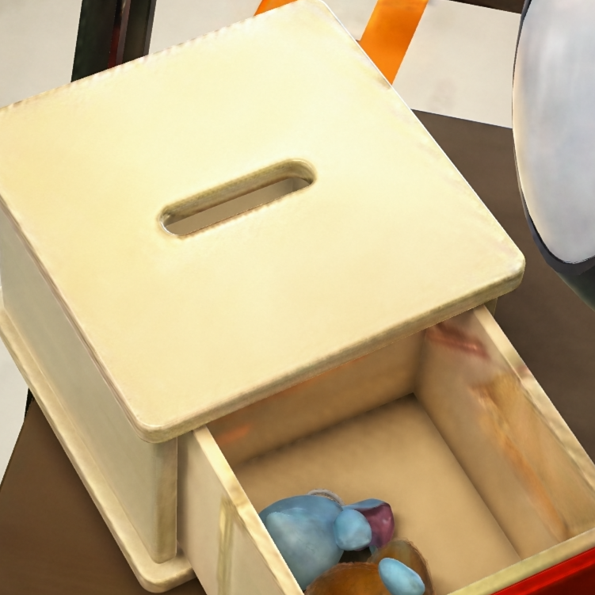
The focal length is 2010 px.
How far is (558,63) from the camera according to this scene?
15.31 inches

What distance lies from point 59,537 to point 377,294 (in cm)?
15.8

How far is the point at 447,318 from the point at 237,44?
0.139m

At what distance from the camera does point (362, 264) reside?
68.3 centimetres

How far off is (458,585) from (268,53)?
206 millimetres

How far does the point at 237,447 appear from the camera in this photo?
73.1 centimetres

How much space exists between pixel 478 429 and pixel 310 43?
15.6 centimetres

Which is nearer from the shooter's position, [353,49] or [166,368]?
[166,368]

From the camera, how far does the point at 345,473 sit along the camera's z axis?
0.743 metres

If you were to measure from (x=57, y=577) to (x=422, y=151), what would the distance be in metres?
0.202

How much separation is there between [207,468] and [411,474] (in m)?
0.118

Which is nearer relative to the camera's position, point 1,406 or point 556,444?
point 556,444

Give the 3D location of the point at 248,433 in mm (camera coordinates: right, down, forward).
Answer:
(-18, 49, 727)

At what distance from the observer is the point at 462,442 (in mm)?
739

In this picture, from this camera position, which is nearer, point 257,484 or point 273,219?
point 273,219

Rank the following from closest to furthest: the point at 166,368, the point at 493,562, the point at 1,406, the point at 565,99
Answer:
the point at 565,99
the point at 166,368
the point at 493,562
the point at 1,406

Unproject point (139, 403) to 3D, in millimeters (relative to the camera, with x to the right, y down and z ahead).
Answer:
(-51, 34, 643)

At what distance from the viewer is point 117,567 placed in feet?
2.398

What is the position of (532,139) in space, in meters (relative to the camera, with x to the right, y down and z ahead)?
(0.047, -0.032, 0.402)

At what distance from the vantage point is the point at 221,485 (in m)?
0.642

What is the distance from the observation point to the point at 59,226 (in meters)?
0.686

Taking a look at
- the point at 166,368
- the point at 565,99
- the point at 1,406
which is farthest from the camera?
the point at 1,406

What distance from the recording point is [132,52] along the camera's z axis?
0.876 meters
